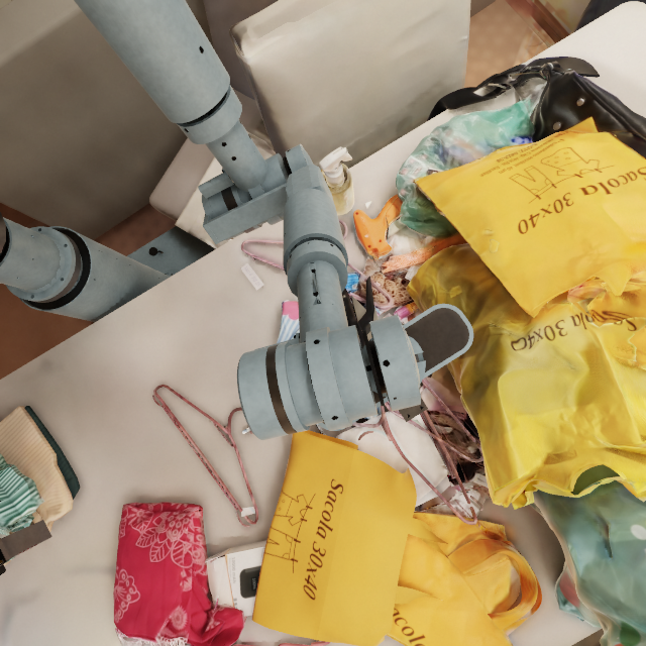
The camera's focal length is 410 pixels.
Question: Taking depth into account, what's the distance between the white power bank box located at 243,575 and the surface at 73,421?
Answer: The vector from the white power bank box located at 243,575 to the surface at 73,421 has a length of 438 millimetres.

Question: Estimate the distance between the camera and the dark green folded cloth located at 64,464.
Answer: The camera's distance to the dark green folded cloth located at 64,464 comes out to 772 millimetres.

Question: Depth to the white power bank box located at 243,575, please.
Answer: Looking through the camera, the white power bank box located at 243,575 is about 693 millimetres away.

